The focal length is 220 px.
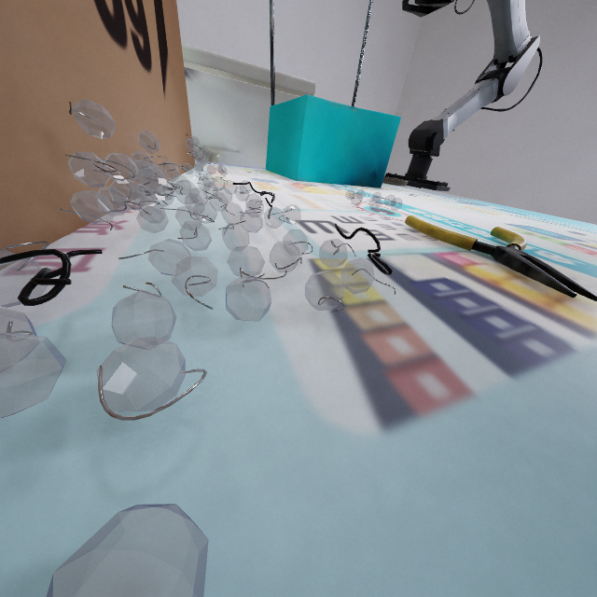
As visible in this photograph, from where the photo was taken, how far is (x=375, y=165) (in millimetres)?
425

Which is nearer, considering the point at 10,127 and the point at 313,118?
the point at 10,127

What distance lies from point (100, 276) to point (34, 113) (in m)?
0.07

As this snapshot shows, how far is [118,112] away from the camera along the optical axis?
138 millimetres

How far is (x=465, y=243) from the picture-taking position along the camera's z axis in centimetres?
14.4

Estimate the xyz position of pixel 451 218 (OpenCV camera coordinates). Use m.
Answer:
(0.178, -0.093, 0.253)

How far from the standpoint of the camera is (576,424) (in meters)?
0.05

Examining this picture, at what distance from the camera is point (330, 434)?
4.0cm

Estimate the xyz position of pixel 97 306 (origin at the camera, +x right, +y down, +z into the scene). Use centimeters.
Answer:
(-5.6, 0.2, 6.1)

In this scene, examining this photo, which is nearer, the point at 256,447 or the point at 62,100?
the point at 256,447

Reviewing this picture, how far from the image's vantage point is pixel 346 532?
0.03 m

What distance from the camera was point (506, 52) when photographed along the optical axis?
2.009 feet

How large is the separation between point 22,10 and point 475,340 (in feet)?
0.63

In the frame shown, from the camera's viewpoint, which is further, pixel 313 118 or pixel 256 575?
pixel 313 118

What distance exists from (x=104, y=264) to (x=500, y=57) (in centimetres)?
109.3

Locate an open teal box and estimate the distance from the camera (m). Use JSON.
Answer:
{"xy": [354, 144], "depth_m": 0.384}

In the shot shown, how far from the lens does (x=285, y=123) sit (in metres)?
0.38

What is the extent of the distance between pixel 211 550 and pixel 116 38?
243 millimetres
